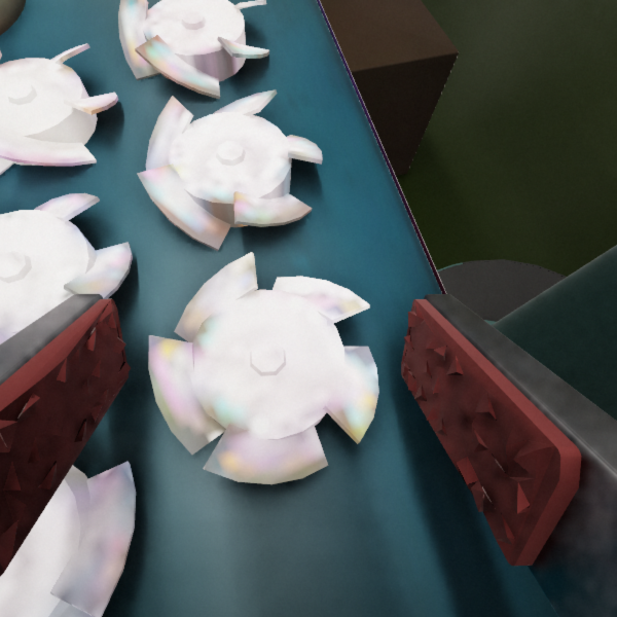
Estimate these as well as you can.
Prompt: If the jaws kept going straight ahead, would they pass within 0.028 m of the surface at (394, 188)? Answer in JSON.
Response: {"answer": false}

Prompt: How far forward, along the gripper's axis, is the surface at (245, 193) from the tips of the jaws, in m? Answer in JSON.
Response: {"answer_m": 0.032}

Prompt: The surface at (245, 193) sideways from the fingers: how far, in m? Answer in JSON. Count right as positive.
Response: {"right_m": -0.005}

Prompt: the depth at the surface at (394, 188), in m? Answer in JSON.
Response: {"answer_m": 0.107}

